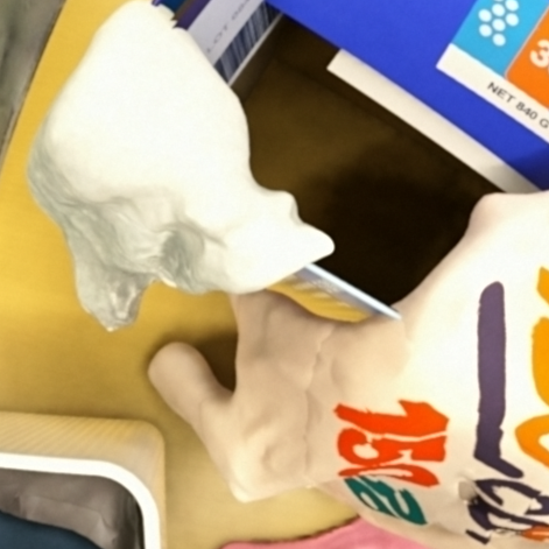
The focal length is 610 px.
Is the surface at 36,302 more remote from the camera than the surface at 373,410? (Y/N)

Y.

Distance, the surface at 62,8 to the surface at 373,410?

40.6 centimetres.

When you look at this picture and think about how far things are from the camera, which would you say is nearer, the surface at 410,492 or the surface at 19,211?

The surface at 410,492.

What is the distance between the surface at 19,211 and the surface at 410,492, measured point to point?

32.5 centimetres.

